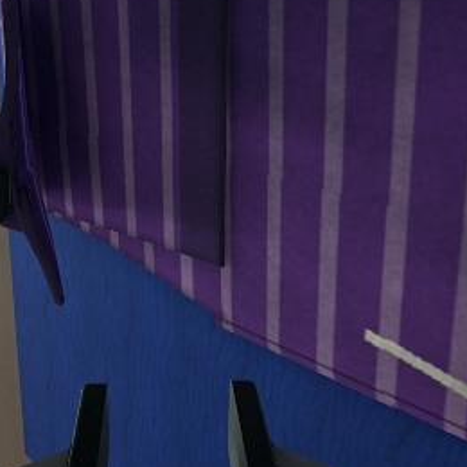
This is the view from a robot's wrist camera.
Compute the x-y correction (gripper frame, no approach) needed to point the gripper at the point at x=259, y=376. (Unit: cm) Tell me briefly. Move the gripper 4.6 centimeters right and 7.5 centimeters down.
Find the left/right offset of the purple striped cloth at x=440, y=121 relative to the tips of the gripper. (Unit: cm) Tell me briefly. Best guess: 9.0 centimeters right.
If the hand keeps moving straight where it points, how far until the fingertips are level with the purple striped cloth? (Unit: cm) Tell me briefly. 6.2 centimeters along the approach axis.
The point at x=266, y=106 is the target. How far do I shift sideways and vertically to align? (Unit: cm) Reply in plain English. Needs 4.1 centimeters right and 6.0 centimeters up to point at the point at x=266, y=106.
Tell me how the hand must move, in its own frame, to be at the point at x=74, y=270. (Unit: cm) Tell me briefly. You'd move 5.4 centimeters left, 6.4 centimeters down and 22.9 centimeters forward.
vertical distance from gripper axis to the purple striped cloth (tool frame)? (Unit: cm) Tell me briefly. Around 6.4 centimeters up, I think.
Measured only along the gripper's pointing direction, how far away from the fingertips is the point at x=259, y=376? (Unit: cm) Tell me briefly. 13.2 centimeters from the fingertips.
